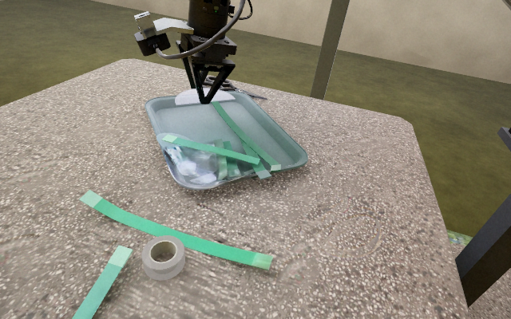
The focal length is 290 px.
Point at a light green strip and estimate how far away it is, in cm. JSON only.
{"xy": [260, 263], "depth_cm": 29.5}
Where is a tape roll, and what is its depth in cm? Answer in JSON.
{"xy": [176, 246], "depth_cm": 29.6}
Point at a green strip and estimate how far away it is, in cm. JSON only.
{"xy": [255, 146], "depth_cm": 47.5}
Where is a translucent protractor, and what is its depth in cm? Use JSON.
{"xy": [189, 97], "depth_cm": 48.2}
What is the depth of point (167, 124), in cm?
52.1
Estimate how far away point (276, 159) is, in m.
0.47
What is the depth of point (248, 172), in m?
0.43
